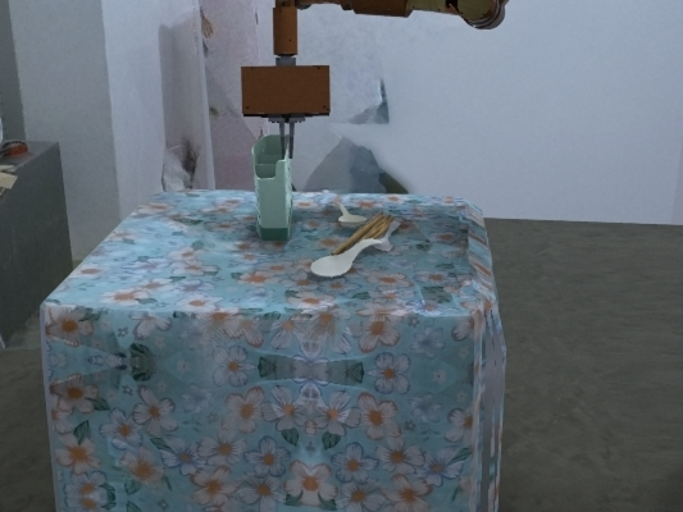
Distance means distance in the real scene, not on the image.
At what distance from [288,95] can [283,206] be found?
0.652ft

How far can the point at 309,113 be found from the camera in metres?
1.578

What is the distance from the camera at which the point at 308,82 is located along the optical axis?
156.2cm

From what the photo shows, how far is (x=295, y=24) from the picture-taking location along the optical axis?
61.34 inches

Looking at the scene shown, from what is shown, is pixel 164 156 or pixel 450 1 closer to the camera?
pixel 450 1

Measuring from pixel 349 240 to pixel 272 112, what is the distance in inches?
10.58

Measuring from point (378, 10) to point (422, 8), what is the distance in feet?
0.249

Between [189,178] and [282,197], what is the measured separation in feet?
5.759

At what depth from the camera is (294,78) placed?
156.1 centimetres

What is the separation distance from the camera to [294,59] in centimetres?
156.8

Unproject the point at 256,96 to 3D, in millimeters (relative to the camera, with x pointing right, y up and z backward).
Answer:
(-149, 281, -1565)

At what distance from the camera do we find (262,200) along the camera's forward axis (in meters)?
1.541

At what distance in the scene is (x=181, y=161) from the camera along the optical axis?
3.219 m

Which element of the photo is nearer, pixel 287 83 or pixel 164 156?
pixel 287 83

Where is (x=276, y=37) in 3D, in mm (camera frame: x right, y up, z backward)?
(-114, 383, -1557)

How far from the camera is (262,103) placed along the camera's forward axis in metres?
1.567

